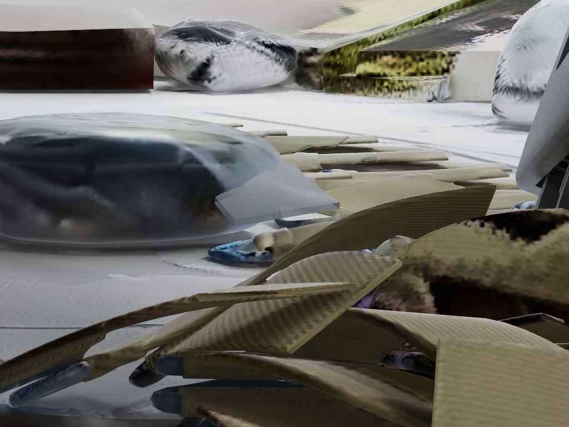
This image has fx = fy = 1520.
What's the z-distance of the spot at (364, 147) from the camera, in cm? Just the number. 119.0
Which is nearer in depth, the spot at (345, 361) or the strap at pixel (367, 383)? strap at pixel (367, 383)
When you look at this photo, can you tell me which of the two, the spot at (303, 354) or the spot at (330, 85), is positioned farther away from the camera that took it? spot at (330, 85)
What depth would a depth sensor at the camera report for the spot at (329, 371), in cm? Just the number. 27.1
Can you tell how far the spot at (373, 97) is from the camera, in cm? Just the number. 202.4
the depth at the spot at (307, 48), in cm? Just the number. 211.6
